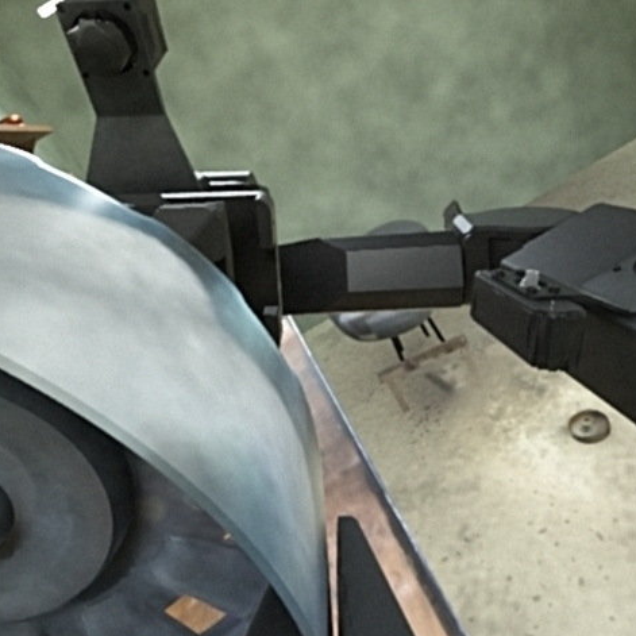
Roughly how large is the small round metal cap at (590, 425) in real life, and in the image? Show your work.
Actual size ~ 12.6 cm
Endpoints: (590, 409), (590, 444)
Size in the image = 444 - 409 = 35 px
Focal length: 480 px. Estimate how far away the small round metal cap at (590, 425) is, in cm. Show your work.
Distance from the camera = focal length * actual size / size in the image = 480 * 12.6 / 35 = 172.8 cm
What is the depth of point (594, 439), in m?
1.62
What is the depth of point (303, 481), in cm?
6.6
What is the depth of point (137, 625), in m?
0.11
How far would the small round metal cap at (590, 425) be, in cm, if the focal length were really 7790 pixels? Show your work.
Distance from the camera = focal length * actual size / size in the image = 7790 * 12.6 / 35 = 2804.4 cm
